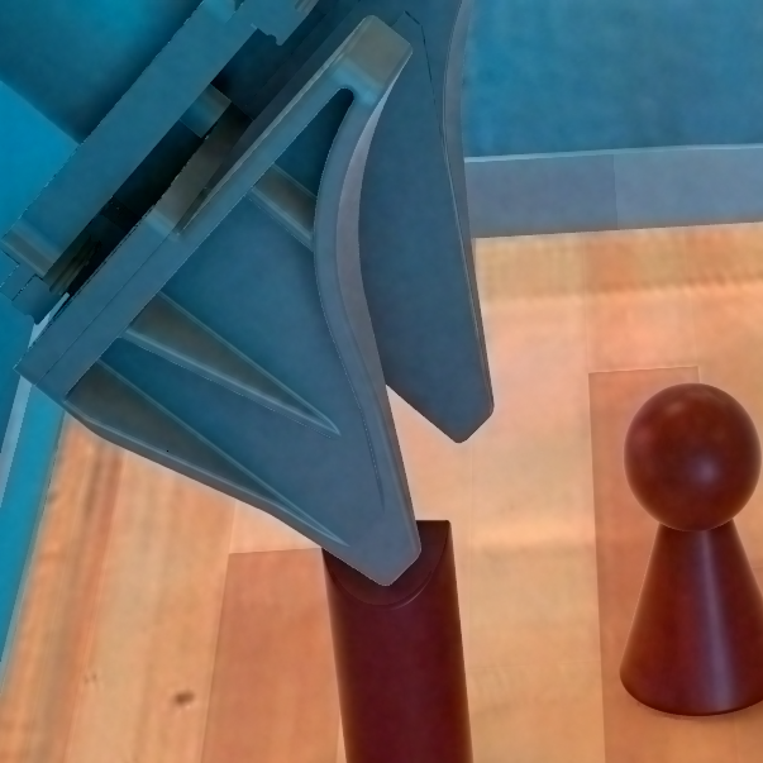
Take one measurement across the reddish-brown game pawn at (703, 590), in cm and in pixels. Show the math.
Physical size ≈ 7.7 cm
Endpoints: (703, 383), (703, 715)
Size in the image = 715 − 383 = 332 px
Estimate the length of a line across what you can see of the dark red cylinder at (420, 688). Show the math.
Physical size ≈ 2.7 cm
Endpoints: (339, 698), (466, 684)
Size in the image = √((466 − 339)² + (698 − 684)²) = 128 px
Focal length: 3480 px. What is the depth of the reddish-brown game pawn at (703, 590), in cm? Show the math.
Depth = focal length × physical size / size in the image = 3480 × 7.7 / 332 = 80.7 cm
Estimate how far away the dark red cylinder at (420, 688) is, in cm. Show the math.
Depth = focal length × physical size / size in the image = 3480 × 2.7 / 128 = 73.4 cm
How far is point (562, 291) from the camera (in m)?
0.976
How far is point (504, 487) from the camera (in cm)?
88.1
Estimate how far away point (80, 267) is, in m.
0.670
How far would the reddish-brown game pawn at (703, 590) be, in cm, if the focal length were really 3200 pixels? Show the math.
Depth = focal length × physical size / size in the image = 3200 × 7.7 / 332 = 74.2 cm
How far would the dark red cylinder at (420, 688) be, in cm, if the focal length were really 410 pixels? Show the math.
Depth = focal length × physical size / size in the image = 410 × 2.7 / 128 = 8.6 cm
